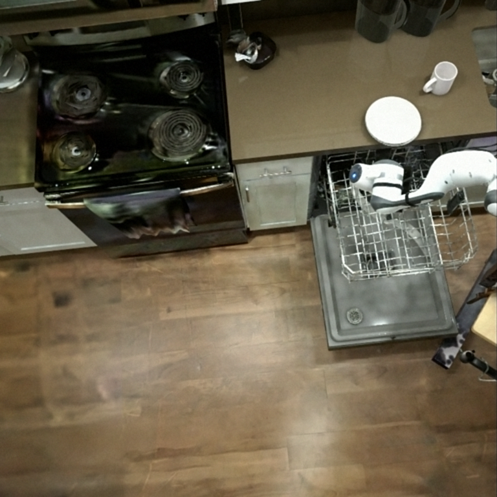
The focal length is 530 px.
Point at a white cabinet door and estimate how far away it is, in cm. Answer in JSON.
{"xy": [266, 204], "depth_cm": 249.3}
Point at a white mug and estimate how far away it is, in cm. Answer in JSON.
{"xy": [439, 87], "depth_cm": 199.9}
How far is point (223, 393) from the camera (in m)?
2.639
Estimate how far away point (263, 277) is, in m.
2.812
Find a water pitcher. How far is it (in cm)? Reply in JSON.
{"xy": [375, 17], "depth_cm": 200.7}
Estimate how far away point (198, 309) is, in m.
2.782
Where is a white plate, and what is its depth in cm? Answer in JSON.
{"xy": [405, 120], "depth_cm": 198.9}
